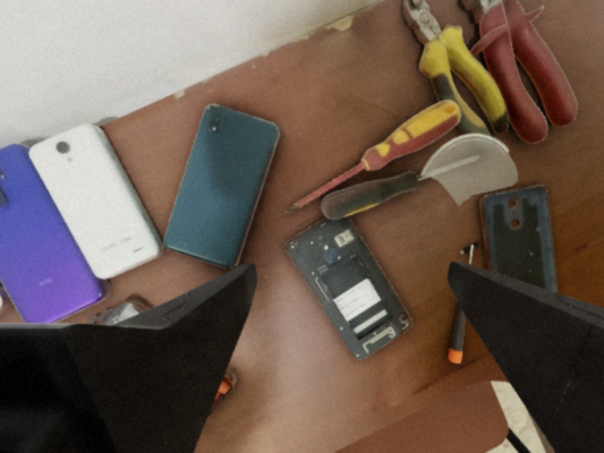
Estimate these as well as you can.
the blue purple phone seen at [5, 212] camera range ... 22.3 centimetres
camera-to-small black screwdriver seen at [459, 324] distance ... 23.4 centimetres
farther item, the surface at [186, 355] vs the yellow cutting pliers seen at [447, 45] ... the yellow cutting pliers seen at [447, 45]
